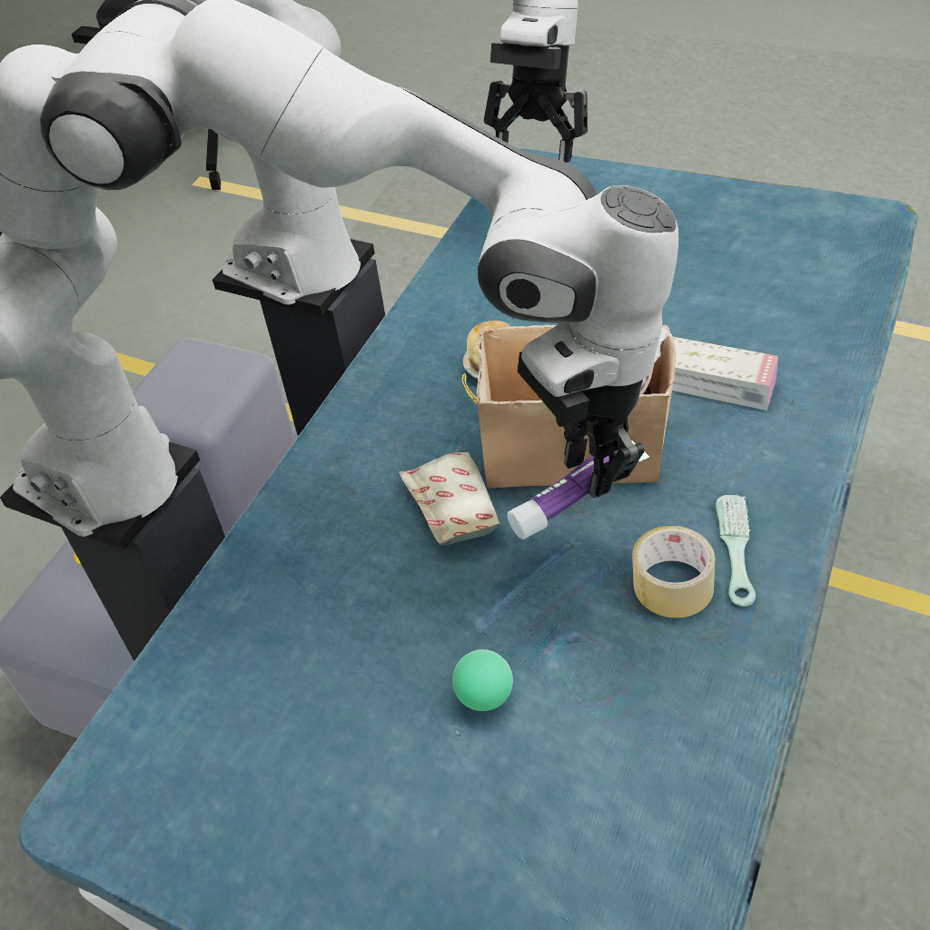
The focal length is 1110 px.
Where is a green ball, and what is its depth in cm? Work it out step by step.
Position in the image: (482, 668)
Endpoints: (468, 653), (496, 707)
Span in the image = √((496 − 468)² + (707 − 653)²) = 61 px
Actual span ≈ 6.4 cm
Distance = focal length × actual span ÷ span in the image = 1110 × 6.4 ÷ 61 = 116.5 cm
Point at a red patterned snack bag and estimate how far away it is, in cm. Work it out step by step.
Position in the image: (455, 479)
Endpoints: (422, 511), (484, 486)
Span in the image = √((484 − 422)² + (511 − 486)²) = 67 px
Actual span ≈ 8.5 cm
Distance = focal length × actual span ÷ span in the image = 1110 × 8.5 ÷ 67 = 140.8 cm
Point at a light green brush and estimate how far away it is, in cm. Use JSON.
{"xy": [737, 519], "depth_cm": 133.2}
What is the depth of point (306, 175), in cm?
97.1
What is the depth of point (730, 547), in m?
1.321
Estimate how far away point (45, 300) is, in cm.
118.2
